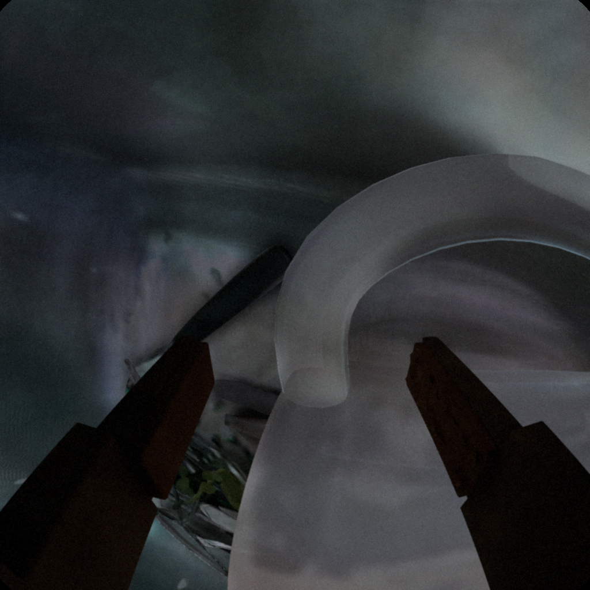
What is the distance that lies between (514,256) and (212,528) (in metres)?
0.307

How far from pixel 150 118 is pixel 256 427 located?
0.525 feet

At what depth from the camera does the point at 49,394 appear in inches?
5.84

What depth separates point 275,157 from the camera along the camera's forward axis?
0.092 m

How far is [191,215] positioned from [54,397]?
178 mm

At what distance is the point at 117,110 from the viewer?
6.3 cm

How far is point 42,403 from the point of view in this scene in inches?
5.59

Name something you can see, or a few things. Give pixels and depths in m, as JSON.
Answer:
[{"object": "table knife", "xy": [228, 392], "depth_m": 0.168}]

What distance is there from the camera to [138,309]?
188mm

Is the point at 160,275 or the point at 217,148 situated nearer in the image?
the point at 217,148

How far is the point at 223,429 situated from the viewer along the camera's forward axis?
176mm

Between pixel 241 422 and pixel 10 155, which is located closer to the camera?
pixel 10 155

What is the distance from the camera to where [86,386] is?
0.591 feet

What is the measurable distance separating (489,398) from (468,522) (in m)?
0.023

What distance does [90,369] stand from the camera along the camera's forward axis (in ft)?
0.594

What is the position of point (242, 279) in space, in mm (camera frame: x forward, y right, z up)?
(147, -28, 8)

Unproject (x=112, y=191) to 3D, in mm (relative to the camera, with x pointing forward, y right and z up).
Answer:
(148, -119, 67)

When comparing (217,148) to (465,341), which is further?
(465,341)
